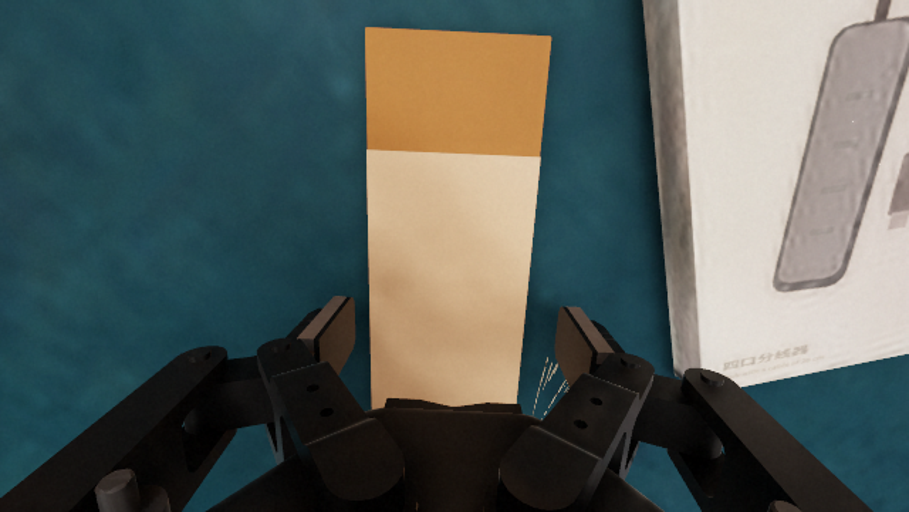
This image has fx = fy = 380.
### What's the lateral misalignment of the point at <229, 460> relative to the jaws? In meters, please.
0.113 m left

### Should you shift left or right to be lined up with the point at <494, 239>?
Right

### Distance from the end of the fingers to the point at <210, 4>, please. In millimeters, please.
146 mm

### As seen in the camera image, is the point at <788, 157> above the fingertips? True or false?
True

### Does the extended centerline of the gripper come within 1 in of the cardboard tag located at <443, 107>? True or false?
False

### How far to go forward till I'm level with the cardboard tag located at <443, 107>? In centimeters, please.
1.2 cm

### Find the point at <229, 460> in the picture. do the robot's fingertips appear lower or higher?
Higher

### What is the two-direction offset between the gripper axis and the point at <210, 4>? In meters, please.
0.088 m left and 0.116 m up

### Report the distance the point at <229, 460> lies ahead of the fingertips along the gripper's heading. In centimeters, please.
1.2 cm

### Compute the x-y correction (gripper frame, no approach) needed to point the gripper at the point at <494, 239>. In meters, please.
0.016 m right and 0.030 m up

